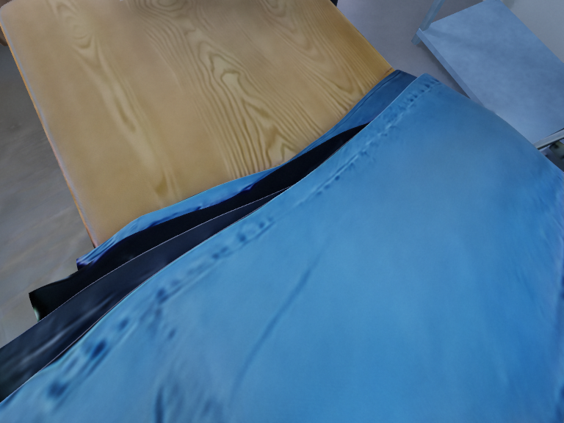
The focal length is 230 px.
Input: how far away is point (427, 358) from the camera in this shot
Output: 186 millimetres.
Input: Find the depth of point (549, 225).
Output: 236 millimetres.
Input: From the camera, how far is point (63, 305)?
Output: 214 millimetres.
Input: Estimate how far from the lens point (467, 324) is.
Output: 194 millimetres.
Input: Report the depth difference of point (479, 111) with respect to point (106, 310).
Output: 128 millimetres.
Input: How far is it from point (224, 305) over to point (549, 225)?
Output: 334 millimetres.
Input: What is the true 3D distance from point (427, 358) to point (479, 111)?
Output: 349 millimetres.
